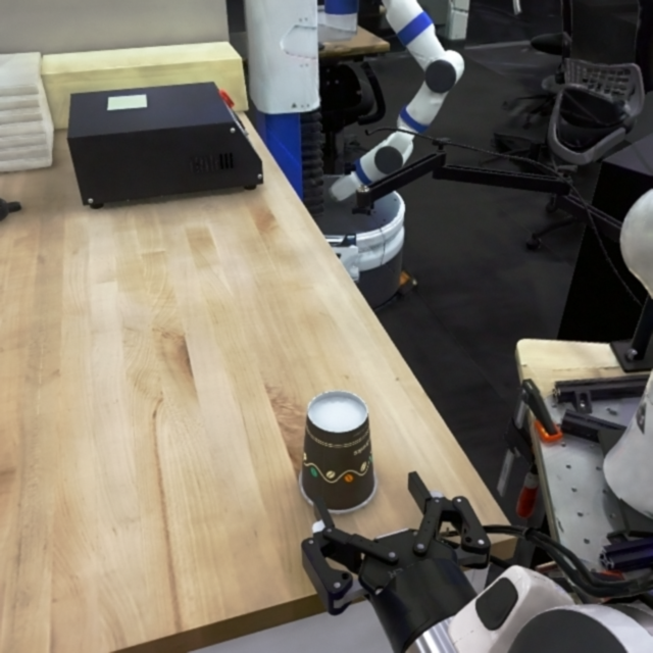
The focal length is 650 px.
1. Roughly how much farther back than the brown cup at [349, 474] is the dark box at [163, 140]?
about 0.56 m
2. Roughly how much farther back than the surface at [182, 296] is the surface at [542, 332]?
about 1.39 m
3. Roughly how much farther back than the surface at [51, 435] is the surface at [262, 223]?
about 0.44 m
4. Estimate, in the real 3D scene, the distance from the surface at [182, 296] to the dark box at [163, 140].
about 0.37 m
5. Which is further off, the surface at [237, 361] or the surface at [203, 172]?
the surface at [203, 172]
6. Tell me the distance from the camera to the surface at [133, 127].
about 1.21 m
